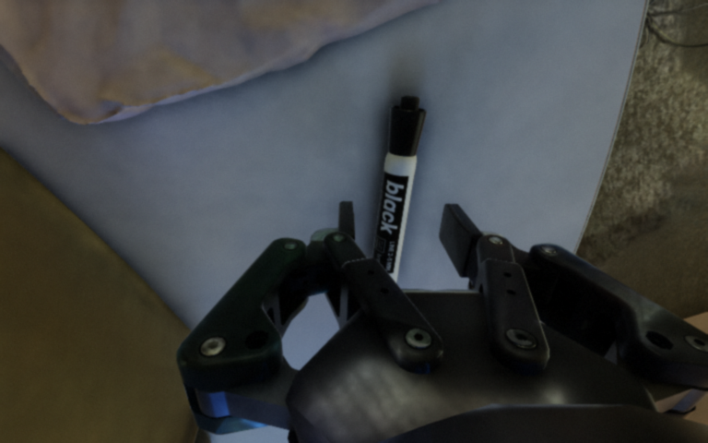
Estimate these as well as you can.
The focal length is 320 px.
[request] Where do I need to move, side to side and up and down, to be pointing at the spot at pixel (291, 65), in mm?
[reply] left: 53 millimetres, then up: 74 millimetres
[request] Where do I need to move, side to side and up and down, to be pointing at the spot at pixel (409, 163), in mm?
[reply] right: 8 millimetres, then up: 26 millimetres
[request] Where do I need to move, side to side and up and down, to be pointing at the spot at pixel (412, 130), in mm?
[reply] right: 7 millimetres, then up: 44 millimetres
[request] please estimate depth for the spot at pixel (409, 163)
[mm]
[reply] 170 millimetres
